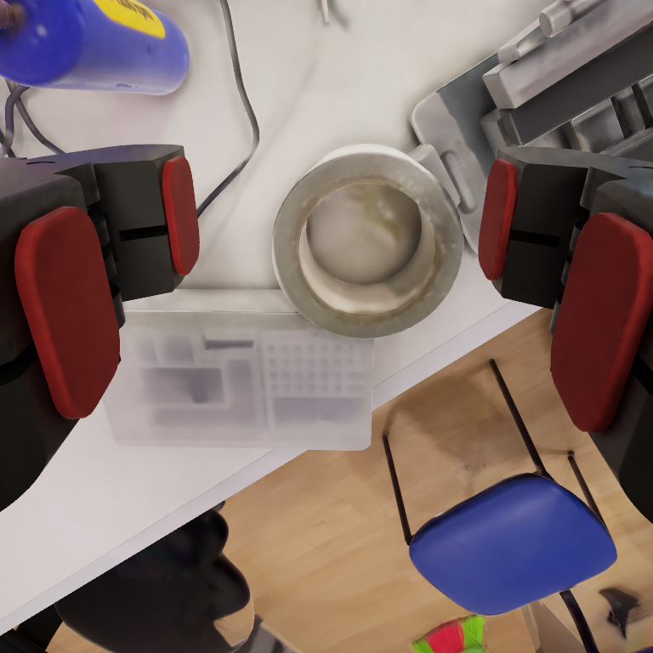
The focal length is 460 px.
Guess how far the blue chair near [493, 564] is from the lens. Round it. 1.11 m
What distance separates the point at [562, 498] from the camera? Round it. 1.02 m
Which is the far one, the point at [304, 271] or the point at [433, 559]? the point at [433, 559]
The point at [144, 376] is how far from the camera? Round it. 0.31 m
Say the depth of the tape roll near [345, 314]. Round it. 0.27 m
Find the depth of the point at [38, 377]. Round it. 0.07 m
